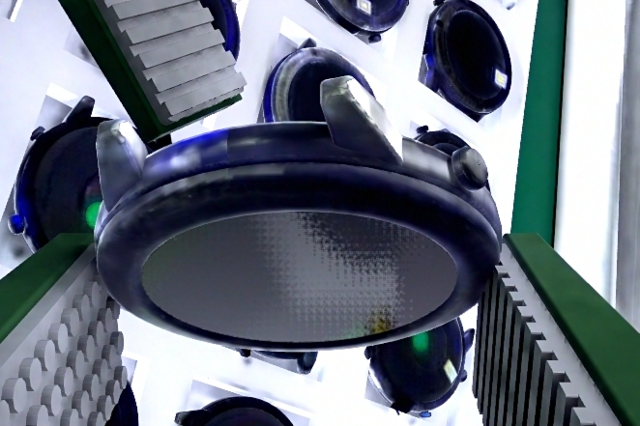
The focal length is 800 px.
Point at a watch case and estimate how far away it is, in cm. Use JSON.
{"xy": [302, 259], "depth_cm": 9.4}
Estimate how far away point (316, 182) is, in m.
0.08
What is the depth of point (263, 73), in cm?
27.0
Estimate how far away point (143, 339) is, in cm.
22.8
